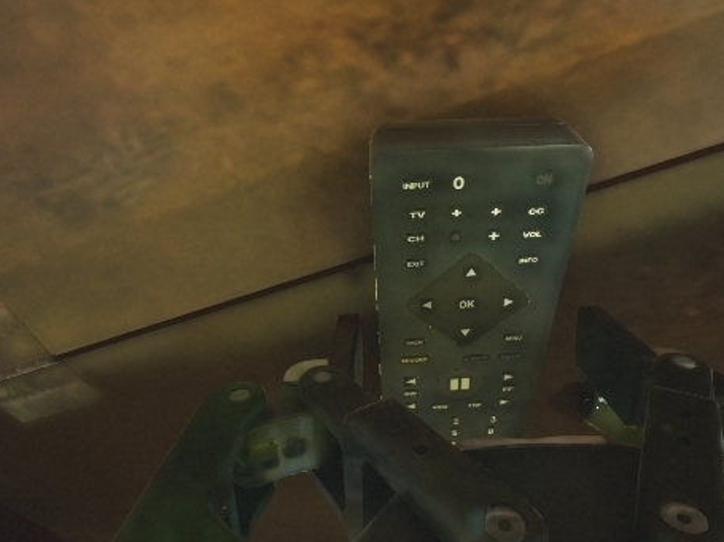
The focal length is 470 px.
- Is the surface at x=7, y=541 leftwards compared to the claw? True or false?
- true
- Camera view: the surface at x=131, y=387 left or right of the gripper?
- left
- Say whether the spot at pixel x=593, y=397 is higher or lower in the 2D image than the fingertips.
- lower
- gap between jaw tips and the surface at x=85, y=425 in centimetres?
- around 17.7 centimeters
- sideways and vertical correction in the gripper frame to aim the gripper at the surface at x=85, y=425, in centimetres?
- left 16.3 centimeters / down 6.2 centimeters
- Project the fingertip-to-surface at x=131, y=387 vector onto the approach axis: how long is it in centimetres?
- around 2.3 centimeters
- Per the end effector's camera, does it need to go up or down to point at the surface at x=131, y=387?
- down
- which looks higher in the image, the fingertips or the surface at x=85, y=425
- the fingertips
